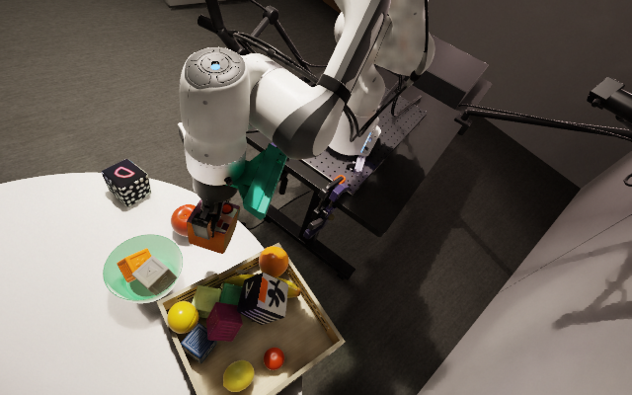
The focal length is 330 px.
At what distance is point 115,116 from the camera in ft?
6.653

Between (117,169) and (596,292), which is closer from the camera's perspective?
(117,169)

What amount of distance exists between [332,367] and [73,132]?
1887mm

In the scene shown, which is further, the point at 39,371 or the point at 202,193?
the point at 39,371

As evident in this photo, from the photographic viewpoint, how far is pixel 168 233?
84.0 cm

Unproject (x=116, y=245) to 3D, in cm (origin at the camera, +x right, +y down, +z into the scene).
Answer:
(-48.1, 11.5, 79.2)

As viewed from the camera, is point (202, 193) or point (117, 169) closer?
point (202, 193)

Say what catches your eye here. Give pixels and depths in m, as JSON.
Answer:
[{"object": "magenta cube", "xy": [218, 320], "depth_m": 0.642}, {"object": "yellow lemon", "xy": [238, 373], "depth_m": 0.635}, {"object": "large orange fruit", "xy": [274, 256], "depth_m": 0.757}, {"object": "yellow orange fruit", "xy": [176, 317], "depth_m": 0.637}, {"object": "gray cube", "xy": [152, 275], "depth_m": 0.670}, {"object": "black cube", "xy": [124, 185], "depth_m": 0.807}]

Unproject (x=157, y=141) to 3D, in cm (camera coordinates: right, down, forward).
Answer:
(-95.3, -33.5, 197.8)

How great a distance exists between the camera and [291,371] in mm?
705

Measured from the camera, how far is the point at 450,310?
172.0 cm

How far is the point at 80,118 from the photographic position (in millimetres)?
1959

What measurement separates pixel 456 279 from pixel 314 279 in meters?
0.820

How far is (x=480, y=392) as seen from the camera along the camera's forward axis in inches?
38.11

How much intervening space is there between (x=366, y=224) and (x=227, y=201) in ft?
1.446

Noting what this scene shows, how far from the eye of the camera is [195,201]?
0.914 meters

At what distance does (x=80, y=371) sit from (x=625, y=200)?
200.1 centimetres

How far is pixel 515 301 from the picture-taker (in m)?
1.447
